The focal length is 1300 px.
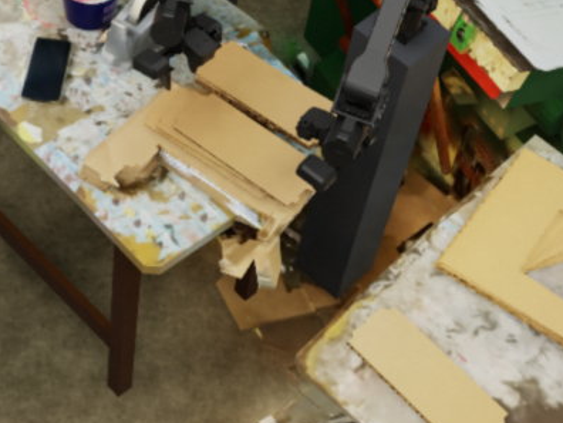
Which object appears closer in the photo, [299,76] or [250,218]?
[250,218]

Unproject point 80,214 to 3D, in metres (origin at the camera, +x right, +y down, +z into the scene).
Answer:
(-0.506, 0.007, 3.251)

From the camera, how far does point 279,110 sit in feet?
8.453

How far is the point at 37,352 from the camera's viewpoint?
9.844ft

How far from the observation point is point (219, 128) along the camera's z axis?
2.489 m

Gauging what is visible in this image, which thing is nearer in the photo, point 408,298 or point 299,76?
point 408,298

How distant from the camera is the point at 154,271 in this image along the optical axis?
235.3 cm

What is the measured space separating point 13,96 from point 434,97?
0.916 meters

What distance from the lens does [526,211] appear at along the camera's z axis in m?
2.504

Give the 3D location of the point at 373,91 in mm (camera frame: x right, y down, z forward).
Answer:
(150, -196, 2141)

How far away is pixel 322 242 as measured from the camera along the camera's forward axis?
3.074 metres

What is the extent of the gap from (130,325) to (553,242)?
0.895 metres

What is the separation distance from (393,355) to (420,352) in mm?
50

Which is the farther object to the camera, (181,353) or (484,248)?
(181,353)

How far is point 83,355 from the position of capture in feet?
9.883

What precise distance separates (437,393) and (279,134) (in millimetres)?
626

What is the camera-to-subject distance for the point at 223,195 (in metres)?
2.432

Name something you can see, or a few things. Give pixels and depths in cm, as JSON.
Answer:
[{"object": "blue tub", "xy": [76, 10], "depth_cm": 261.4}, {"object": "black phone", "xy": [43, 76], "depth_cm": 256.5}]
